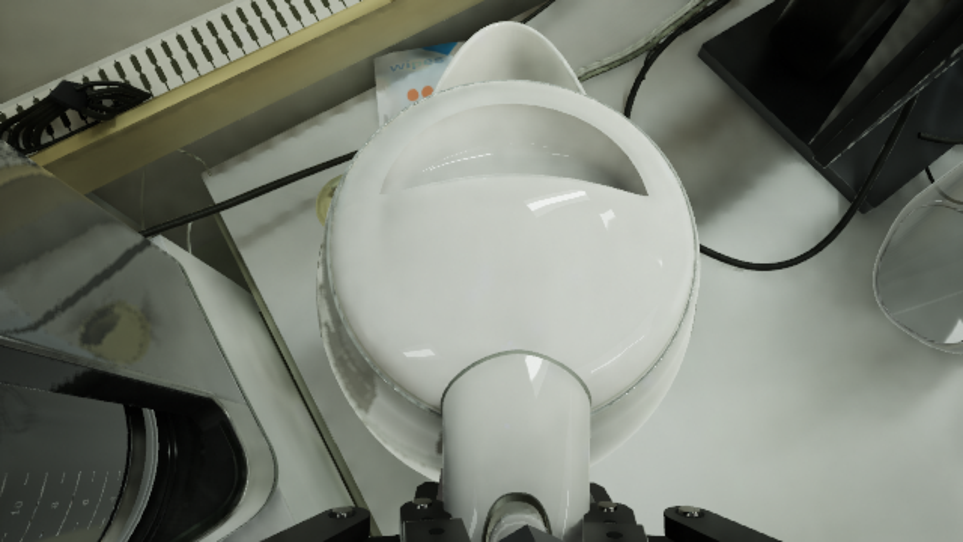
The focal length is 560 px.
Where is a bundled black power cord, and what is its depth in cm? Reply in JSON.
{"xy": [60, 104], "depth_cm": 38.6}
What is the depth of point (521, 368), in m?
0.14
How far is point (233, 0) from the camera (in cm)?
45.0
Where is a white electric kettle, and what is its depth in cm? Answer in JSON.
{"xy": [482, 289], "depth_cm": 13.7}
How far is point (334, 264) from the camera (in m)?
0.15
